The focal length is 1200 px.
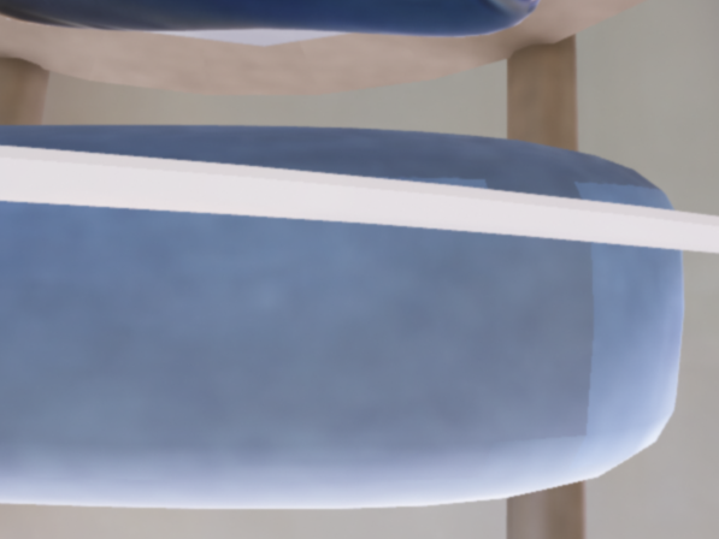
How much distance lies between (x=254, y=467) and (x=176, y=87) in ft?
1.575

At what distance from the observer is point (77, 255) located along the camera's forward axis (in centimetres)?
12.2

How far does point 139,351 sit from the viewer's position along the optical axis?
12.2cm

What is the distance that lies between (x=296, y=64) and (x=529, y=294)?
17.70 inches

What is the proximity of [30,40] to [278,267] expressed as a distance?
45.9cm

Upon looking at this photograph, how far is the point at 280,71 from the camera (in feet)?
1.864

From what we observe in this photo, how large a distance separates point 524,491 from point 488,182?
3.6cm

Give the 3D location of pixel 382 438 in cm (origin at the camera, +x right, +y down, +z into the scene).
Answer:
(0.2, 1.7, 12.2)

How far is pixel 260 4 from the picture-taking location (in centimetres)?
45.3

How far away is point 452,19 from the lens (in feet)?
1.518

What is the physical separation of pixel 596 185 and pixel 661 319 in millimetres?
18

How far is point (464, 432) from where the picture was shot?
124 mm

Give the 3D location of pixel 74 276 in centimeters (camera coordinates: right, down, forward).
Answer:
(-2.9, 0.1, 12.2)

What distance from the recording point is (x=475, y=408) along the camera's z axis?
12.4 cm

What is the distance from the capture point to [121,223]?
0.122 m

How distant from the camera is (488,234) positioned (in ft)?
0.407

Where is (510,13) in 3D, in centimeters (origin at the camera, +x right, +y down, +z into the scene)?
(5.8, -9.9, 46.4)
